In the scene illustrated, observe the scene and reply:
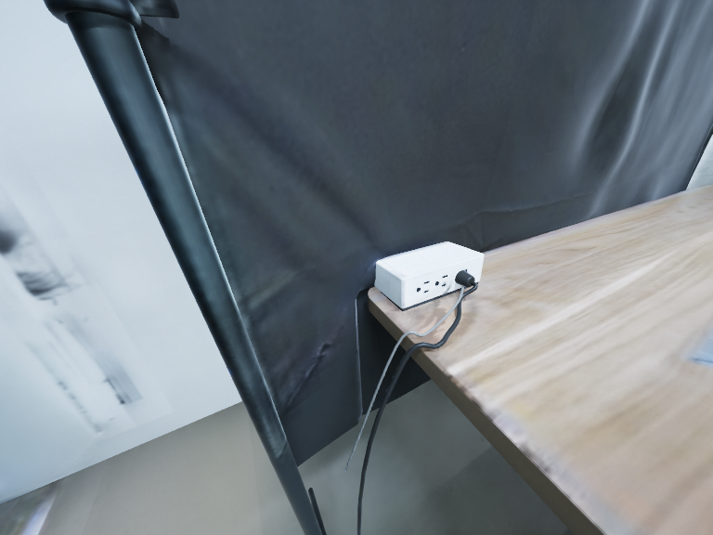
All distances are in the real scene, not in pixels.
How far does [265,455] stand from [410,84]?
122.5cm

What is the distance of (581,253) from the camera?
0.437 metres

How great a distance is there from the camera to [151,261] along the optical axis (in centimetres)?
78.7

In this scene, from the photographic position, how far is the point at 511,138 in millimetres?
353

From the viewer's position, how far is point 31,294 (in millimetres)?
686

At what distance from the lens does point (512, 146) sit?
36.2 cm

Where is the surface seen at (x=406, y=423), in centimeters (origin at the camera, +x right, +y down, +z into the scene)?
(21.1, 65.9, 103.3)

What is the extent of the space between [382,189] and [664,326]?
0.341m

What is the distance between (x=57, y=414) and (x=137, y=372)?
0.249 metres

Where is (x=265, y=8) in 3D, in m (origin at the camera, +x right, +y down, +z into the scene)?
(-0.065, -0.184, 0.173)

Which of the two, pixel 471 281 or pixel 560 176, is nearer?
pixel 471 281

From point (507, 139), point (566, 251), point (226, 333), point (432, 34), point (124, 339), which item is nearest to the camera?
point (226, 333)

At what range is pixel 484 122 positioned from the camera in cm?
32.0

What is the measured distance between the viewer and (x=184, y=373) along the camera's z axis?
977 millimetres

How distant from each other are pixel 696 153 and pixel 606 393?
1.326 meters

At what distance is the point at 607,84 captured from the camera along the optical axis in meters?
0.416

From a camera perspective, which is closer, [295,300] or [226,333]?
[226,333]

